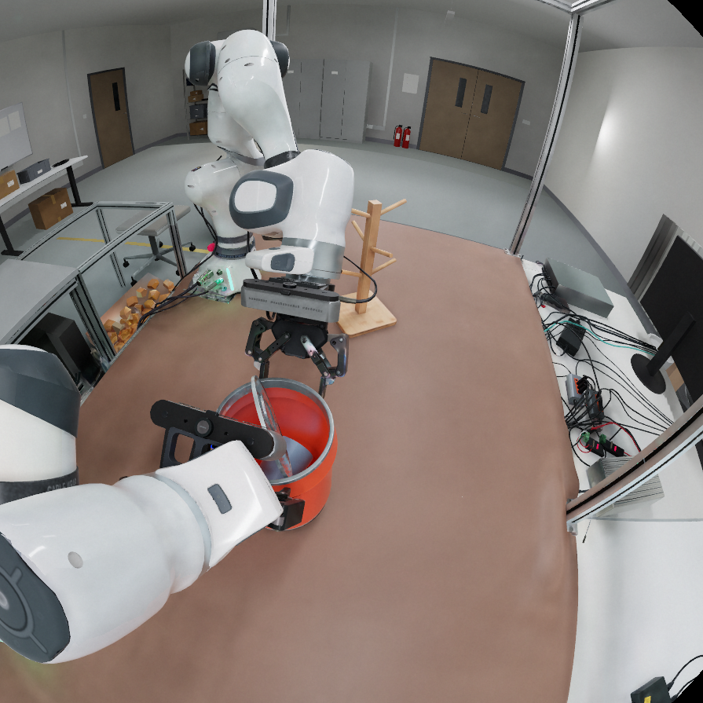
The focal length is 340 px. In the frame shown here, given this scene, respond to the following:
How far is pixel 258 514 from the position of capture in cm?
20.0

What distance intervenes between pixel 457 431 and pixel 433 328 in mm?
337

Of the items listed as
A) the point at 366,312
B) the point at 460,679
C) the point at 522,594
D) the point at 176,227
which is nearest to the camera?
the point at 460,679

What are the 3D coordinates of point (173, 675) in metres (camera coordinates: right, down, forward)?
(-0.280, 0.532, 0.304)

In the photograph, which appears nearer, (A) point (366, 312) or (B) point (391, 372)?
(B) point (391, 372)

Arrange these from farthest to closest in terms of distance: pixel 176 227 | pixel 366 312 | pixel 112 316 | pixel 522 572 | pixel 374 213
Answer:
pixel 112 316 → pixel 176 227 → pixel 366 312 → pixel 374 213 → pixel 522 572

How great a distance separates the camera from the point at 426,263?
1.20 m

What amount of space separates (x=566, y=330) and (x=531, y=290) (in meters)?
0.27

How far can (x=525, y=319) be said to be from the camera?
1.04 metres

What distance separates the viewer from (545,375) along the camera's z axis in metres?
0.86

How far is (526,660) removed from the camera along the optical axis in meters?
0.36

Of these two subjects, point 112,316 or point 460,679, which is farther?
point 112,316

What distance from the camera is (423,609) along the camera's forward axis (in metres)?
0.45

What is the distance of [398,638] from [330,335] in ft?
1.68

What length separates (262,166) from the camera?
768mm

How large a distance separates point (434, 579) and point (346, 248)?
108.5 centimetres

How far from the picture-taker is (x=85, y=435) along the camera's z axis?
0.58 meters

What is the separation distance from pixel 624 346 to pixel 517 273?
0.55 meters

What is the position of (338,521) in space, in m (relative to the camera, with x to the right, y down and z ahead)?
(-0.020, 0.307, 0.554)

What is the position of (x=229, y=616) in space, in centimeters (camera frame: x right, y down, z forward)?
(-19.4, 43.8, 40.6)

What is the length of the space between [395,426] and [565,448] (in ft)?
1.47

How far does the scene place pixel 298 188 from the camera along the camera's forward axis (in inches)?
15.60
